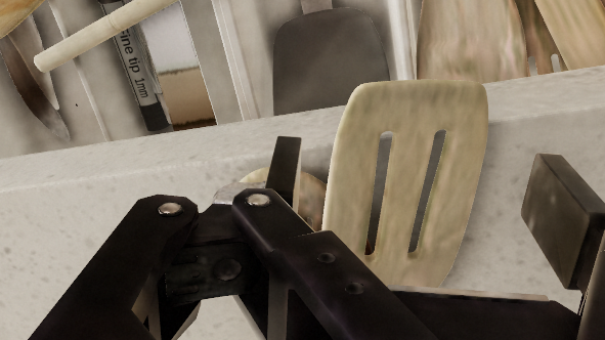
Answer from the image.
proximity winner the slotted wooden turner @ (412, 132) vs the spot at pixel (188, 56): The slotted wooden turner @ (412, 132)
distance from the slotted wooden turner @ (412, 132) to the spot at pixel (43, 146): 31.7 cm
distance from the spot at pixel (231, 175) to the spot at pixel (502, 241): 11.3 cm
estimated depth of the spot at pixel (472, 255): 23.2 cm
